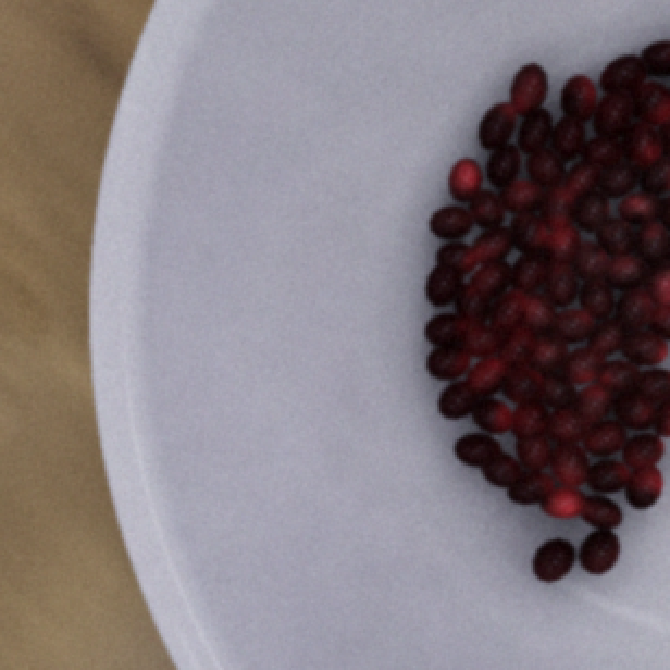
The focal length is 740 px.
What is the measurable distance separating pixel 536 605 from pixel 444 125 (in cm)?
7.4

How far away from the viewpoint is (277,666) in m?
0.077

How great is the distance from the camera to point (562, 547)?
0.106 meters

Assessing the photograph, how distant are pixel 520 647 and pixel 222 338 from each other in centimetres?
6.1

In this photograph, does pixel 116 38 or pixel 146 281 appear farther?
pixel 116 38

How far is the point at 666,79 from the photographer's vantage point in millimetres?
117

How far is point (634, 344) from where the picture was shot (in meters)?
0.109

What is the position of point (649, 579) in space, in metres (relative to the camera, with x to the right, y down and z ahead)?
(0.048, 0.037, 0.108)

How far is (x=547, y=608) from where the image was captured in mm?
107

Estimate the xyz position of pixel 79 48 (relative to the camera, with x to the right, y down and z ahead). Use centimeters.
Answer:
(-4.6, -5.1, 13.9)

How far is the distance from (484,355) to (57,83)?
0.091 metres

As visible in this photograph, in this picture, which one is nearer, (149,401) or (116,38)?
(149,401)

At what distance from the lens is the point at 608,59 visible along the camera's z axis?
11.7 centimetres

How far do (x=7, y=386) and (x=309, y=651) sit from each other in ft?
0.267

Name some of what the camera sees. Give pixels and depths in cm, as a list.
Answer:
- red bean (594, 562): 10.4 cm

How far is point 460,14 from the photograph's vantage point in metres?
0.106

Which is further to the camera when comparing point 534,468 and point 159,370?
point 534,468

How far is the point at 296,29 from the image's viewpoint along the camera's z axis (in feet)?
0.302
